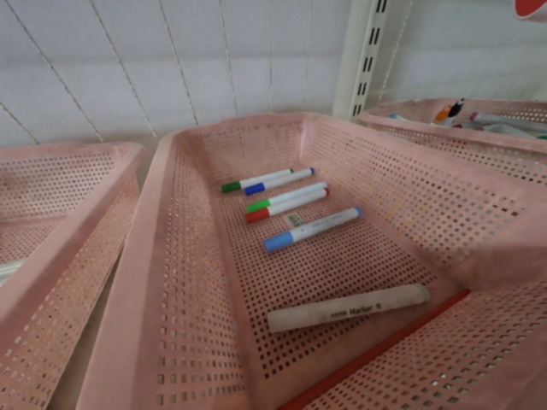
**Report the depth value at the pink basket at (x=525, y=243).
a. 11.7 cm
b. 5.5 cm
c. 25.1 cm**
a

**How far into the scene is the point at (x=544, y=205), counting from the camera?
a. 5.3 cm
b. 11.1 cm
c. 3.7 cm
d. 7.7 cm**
b

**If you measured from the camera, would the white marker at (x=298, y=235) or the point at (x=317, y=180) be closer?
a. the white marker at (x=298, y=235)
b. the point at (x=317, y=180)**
a

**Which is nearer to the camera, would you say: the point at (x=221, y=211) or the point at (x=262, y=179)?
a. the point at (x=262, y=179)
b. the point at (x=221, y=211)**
b

